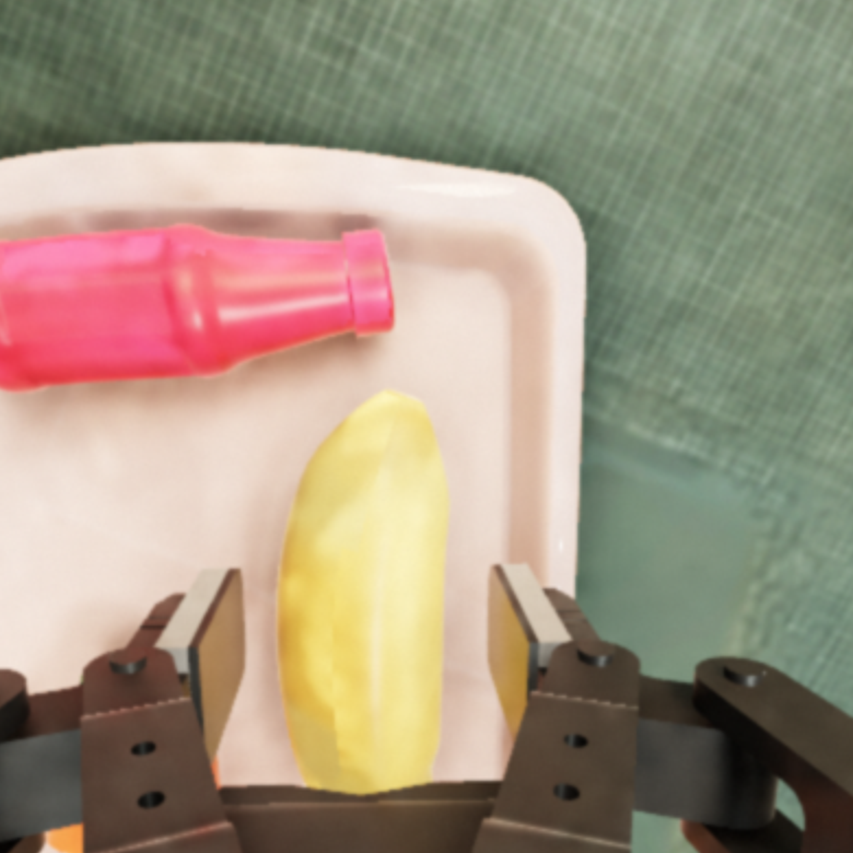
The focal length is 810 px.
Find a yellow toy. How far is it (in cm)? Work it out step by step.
Location: (342, 661)
Edge pixels: (277, 587), (443, 594)
Span in the image = sqrt((443 - 277)^2 + (594 - 587)^2) = 166 px
True span ≈ 3.3 cm
Distance from the camera = focal length * true span / span in the image = 810 * 3.3 / 166 = 16.1 cm
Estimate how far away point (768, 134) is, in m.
0.169
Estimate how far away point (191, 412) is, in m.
0.176
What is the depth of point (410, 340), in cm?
17.3
